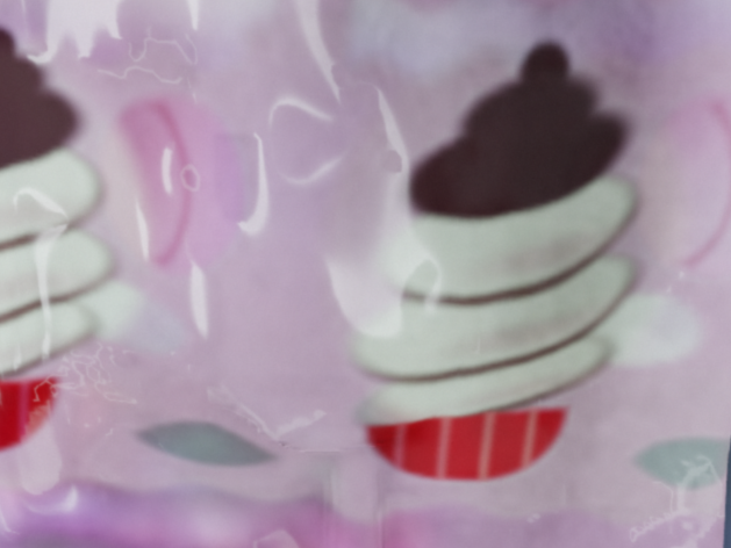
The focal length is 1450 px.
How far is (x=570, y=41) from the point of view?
0.081 meters

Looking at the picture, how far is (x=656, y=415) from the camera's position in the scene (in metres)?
0.093

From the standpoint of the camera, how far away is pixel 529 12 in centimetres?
8.1

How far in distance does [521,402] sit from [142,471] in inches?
0.99

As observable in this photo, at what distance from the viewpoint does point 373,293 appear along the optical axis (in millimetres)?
85

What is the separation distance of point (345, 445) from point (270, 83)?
23 mm

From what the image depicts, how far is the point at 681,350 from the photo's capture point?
9.0 cm

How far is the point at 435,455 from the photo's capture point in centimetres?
9.2

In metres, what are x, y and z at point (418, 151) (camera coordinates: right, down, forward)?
(0.003, -0.007, 0.082)

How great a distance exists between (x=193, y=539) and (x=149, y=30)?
0.117ft

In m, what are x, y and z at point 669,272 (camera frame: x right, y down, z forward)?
(0.018, 0.000, 0.088)

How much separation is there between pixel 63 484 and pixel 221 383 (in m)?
0.016

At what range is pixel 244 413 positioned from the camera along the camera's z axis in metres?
0.089

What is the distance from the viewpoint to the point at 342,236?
0.275 feet

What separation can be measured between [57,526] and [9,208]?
0.080ft

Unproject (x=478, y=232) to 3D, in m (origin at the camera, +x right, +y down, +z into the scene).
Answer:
(0.006, -0.002, 0.084)

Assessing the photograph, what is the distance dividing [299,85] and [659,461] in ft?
0.114

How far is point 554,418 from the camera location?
92mm
